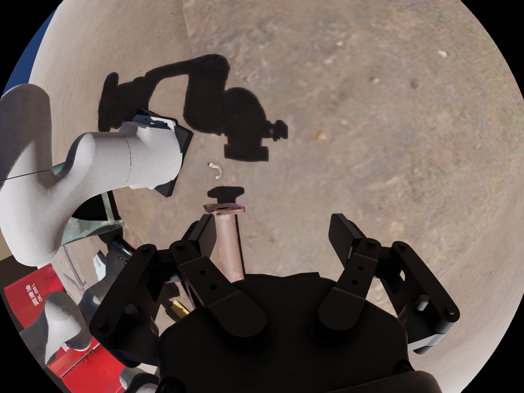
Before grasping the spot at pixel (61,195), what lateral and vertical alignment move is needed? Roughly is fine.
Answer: 11 in to the left and 1 in up.
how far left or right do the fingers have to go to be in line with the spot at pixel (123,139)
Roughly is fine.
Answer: 10 in to the left.
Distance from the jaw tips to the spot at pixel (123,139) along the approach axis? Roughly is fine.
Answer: 6 in.
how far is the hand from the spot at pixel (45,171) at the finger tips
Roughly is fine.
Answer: 12 in.
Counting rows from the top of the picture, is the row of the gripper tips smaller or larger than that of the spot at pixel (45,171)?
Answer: Larger.
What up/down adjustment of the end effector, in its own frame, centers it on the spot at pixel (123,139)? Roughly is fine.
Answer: 3 in up.
